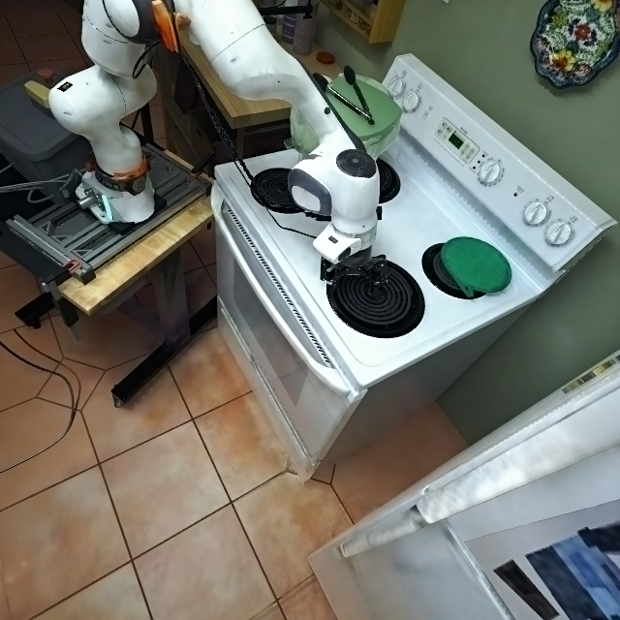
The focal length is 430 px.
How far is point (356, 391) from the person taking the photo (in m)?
0.933

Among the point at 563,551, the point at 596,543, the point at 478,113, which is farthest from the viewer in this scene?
the point at 478,113

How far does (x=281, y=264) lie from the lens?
1038mm

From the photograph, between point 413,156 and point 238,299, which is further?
point 238,299

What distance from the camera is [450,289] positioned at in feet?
3.606

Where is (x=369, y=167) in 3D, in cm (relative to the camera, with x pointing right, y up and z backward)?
(10.0, 24.1, -71.7)

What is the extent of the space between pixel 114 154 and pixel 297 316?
586 mm

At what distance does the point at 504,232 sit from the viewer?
3.837 ft

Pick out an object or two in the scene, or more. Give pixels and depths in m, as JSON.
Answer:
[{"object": "stove knob", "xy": [563, 231], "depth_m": 0.974}, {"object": "green round lid", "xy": [465, 267], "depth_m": 1.112}, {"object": "large coil stove burner", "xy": [379, 309], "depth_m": 1.000}, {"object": "stove bottom drawer", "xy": [294, 453], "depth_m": 1.524}]

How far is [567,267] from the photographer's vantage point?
1.054 metres

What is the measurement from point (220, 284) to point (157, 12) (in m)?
1.034

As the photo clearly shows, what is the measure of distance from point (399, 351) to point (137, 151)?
2.632 ft

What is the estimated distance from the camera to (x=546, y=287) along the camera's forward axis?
111.1 cm

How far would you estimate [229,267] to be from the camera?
56.23 inches

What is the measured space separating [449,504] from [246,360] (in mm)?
1257

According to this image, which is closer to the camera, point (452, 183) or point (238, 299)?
point (452, 183)

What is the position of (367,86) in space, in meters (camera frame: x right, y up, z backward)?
(0.151, 0.586, -1.115)

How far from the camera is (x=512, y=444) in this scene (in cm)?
40.6
